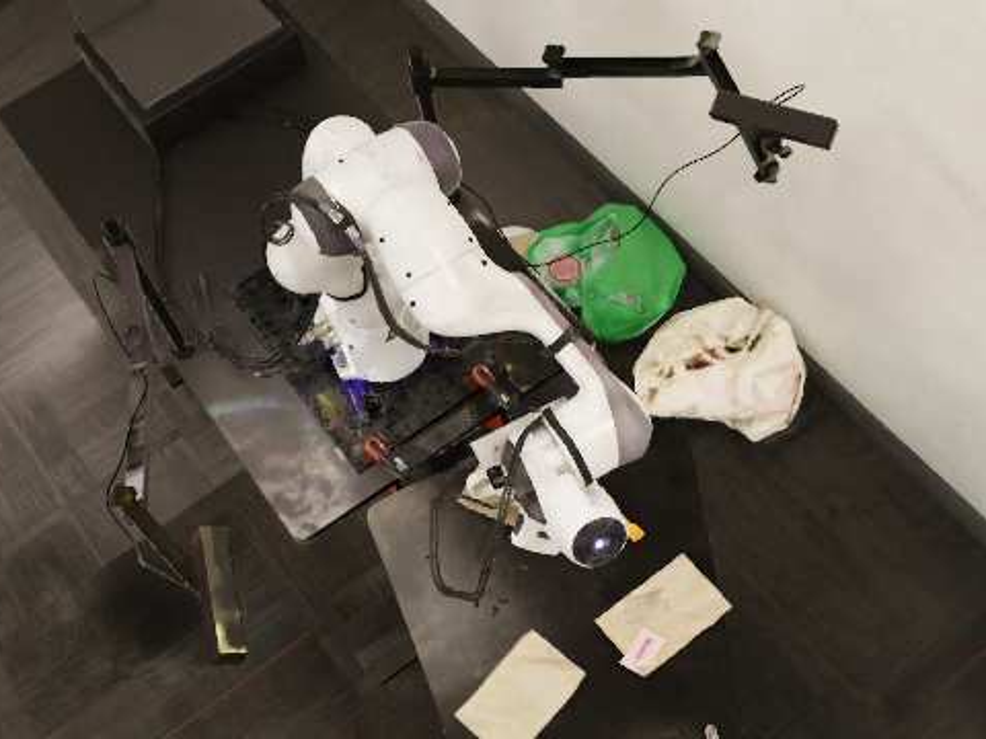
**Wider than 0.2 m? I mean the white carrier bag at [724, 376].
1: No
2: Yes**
2: Yes

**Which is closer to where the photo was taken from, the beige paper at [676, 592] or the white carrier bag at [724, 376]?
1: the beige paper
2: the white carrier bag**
1: the beige paper

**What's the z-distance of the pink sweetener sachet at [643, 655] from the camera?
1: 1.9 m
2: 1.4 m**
1: 1.9 m

